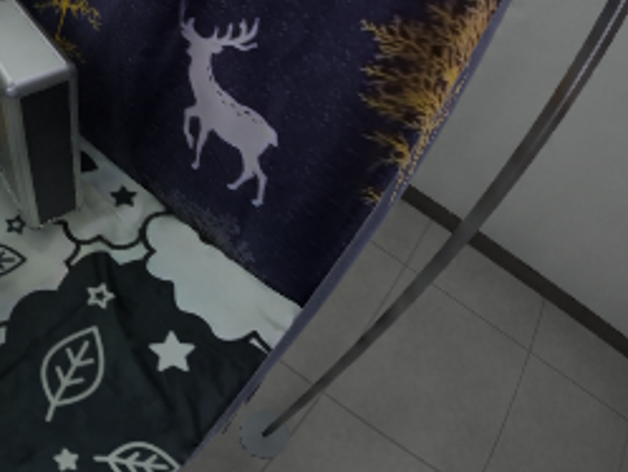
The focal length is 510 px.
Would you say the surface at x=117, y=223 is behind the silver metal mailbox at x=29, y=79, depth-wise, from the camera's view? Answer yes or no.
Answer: yes
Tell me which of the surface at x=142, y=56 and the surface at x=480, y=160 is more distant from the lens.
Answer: The surface at x=480, y=160 is further.
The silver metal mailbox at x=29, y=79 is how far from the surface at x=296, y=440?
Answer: Approximately 1204mm.
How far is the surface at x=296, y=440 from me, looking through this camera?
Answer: That's 1374mm.
